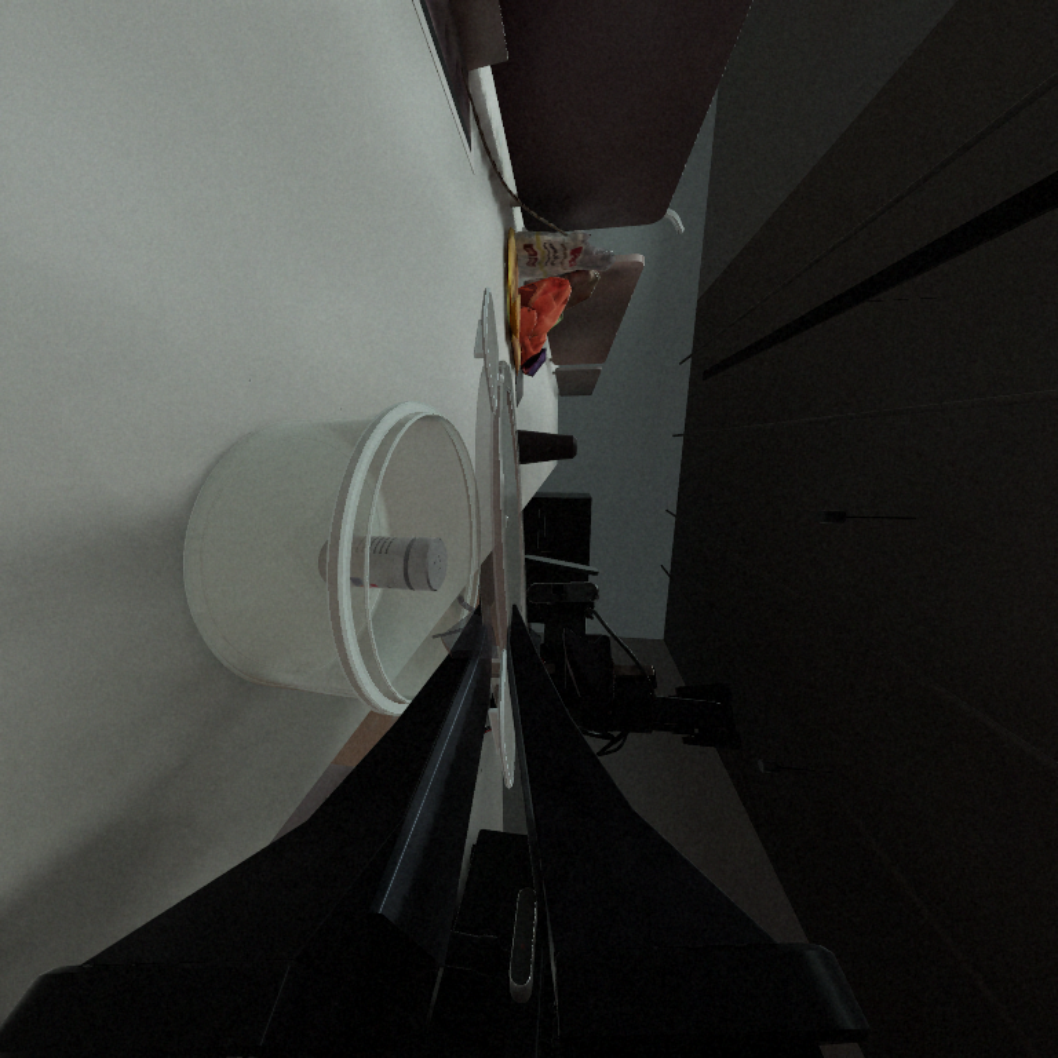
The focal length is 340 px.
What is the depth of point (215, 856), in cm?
14.1
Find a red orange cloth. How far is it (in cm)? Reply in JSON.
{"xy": [537, 306], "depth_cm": 80.0}
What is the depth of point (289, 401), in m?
0.173
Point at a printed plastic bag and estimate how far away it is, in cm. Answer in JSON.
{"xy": [536, 259], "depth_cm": 78.6}
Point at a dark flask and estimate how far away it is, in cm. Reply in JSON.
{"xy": [536, 444], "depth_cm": 84.2}
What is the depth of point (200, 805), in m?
0.135
